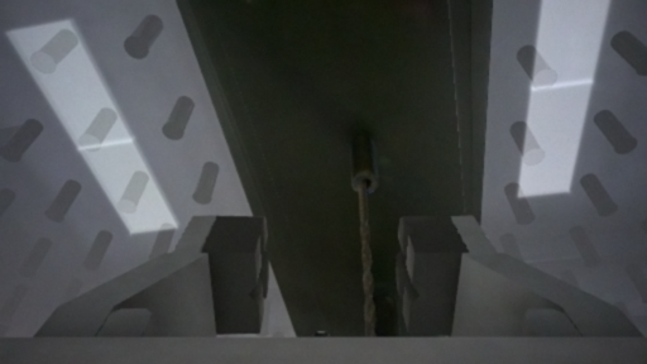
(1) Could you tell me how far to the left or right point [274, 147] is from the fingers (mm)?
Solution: Left by 15 millimetres
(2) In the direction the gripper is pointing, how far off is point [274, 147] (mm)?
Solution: 36 millimetres
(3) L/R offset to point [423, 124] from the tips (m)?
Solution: Right by 0.025 metres
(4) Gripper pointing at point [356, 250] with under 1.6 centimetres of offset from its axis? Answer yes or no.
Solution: No
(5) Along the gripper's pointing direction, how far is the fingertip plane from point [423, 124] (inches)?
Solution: 1.3 inches
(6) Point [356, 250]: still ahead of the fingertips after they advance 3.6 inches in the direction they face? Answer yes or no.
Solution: No
